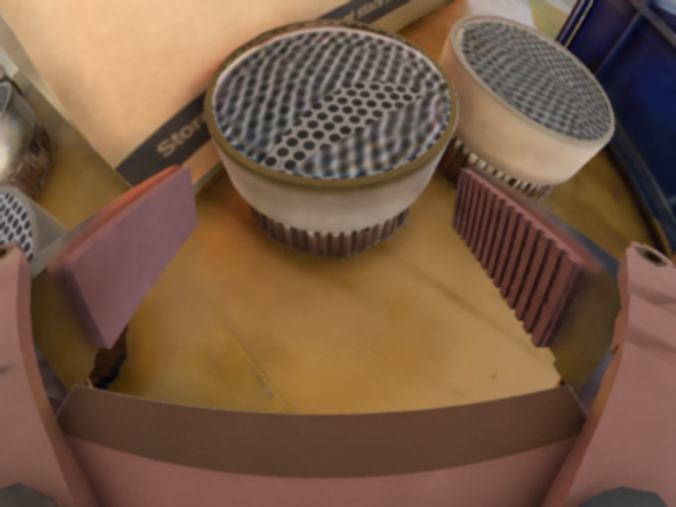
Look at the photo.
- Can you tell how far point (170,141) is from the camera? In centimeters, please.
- Approximately 10.6 centimeters.
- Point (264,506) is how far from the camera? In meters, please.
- Approximately 0.015 meters.
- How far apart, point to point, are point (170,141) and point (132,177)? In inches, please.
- Approximately 0.8 inches.
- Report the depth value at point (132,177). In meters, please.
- Approximately 0.101 meters.
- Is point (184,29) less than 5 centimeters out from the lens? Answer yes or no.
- No.
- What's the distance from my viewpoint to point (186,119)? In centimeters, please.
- Approximately 10.5 centimeters.
